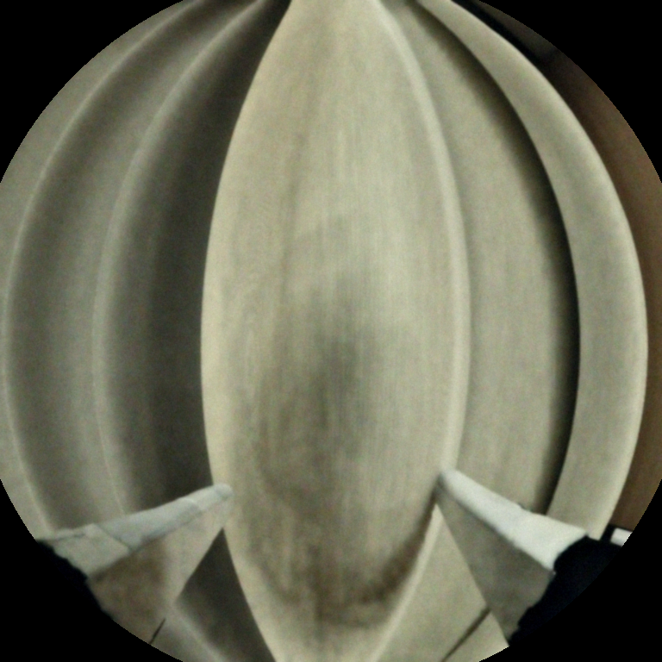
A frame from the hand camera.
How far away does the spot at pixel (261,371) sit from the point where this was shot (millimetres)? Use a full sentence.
Relative to the camera, the spot at pixel (261,371) sits at a depth of 86 mm.
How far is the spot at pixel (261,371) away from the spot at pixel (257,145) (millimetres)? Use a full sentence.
Measured in 3D, the distance from the spot at pixel (261,371) to the spot at pixel (257,145) is 147 mm.
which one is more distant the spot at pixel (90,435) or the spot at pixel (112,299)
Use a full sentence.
Of the pair the spot at pixel (90,435) and the spot at pixel (112,299), the one farther out is the spot at pixel (90,435).
